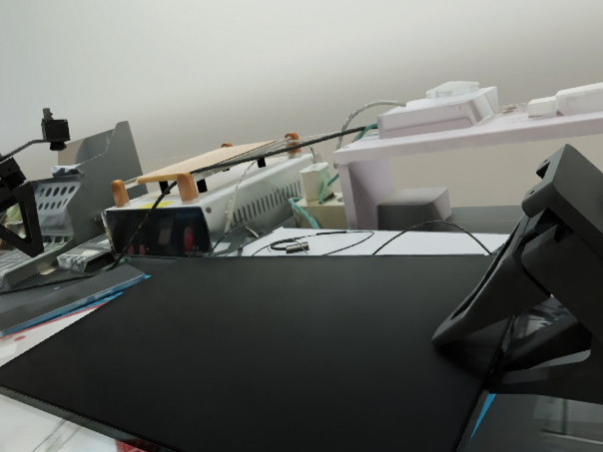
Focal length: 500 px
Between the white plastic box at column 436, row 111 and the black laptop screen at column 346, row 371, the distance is 32.6 cm.
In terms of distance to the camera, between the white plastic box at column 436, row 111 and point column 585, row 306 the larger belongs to the white plastic box at column 436, row 111.
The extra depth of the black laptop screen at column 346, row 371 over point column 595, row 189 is 4.5 cm.
